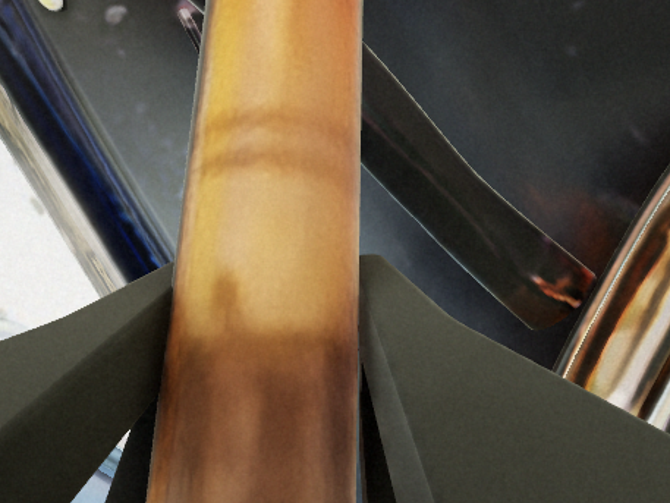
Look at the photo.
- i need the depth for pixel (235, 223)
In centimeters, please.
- Depth: 8.7 centimeters.
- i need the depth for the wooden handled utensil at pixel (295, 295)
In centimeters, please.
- Depth: 8.4 centimeters.
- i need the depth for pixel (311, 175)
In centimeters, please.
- Depth: 9.0 centimeters.
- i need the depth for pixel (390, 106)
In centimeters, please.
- Depth: 23.7 centimeters.
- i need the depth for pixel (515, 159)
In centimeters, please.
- Depth: 32.6 centimeters.
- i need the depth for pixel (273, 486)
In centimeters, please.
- Depth: 7.7 centimeters.
